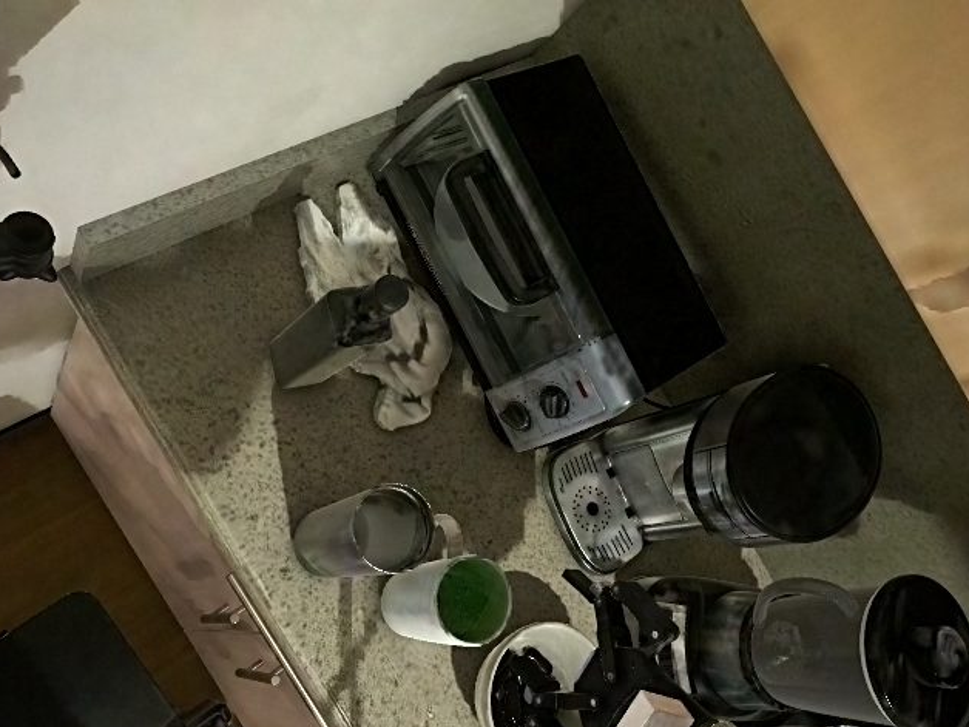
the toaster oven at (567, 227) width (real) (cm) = 28
